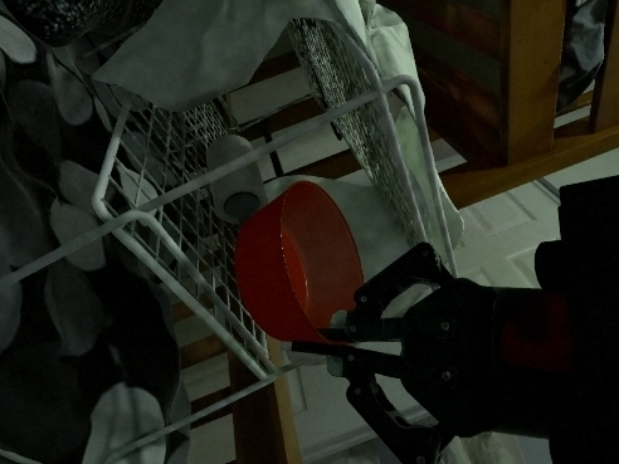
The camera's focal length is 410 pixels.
The depth at the red bowl seen at (301, 258) is fourteen inches.
The depth at pixel (35, 262) is ten inches.
The depth at the wire shelf seen at (375, 91) is ten inches.
The depth at pixel (340, 352) is ten inches.
The depth at the white cloth seen at (185, 43) is thirteen inches.
